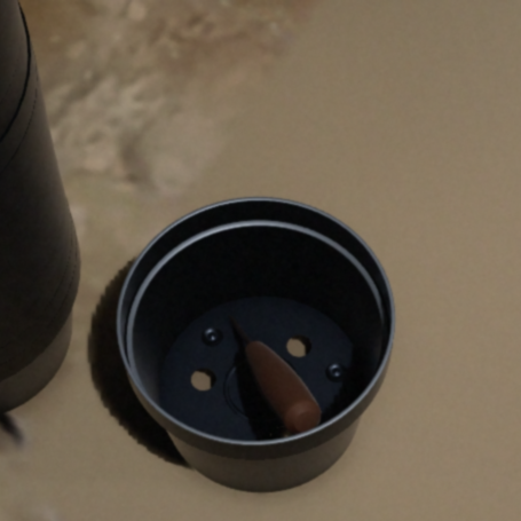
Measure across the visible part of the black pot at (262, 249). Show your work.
Physical size ≈ 15.1 cm
Edges: (184, 458), (319, 209)
Apparent size = √((319 - 184)² + (458 - 209)²) = 283 px
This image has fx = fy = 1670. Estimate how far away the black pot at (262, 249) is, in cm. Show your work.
Distance from the camera = focal length · physical size / apparent size = 1670 · 15.1 / 283 = 89.1 cm
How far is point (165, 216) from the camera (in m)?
1.00
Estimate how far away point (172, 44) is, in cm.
106.1
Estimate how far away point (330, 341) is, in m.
0.94
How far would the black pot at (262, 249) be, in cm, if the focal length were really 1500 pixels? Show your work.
Distance from the camera = focal length · physical size / apparent size = 1500 · 15.1 / 283 = 80.0 cm
